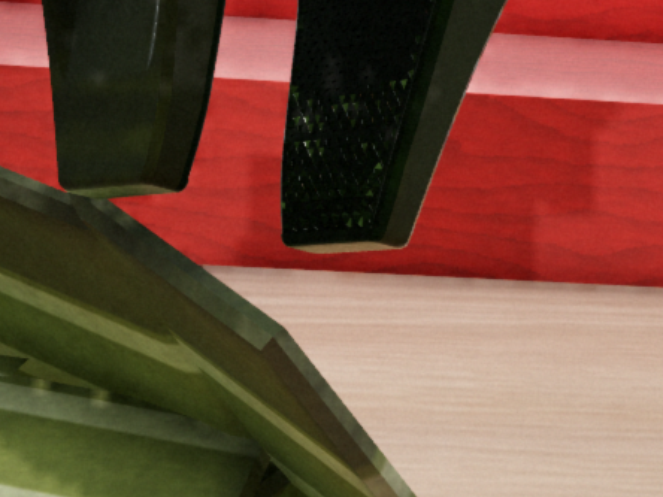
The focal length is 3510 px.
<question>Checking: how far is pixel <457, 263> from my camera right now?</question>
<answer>71.3 centimeters.</answer>
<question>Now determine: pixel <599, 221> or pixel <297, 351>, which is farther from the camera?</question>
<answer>Pixel <599, 221>.</answer>
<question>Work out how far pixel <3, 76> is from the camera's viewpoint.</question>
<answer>68.6 centimeters.</answer>
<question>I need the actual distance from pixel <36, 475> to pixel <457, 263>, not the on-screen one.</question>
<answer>24.3 centimeters.</answer>
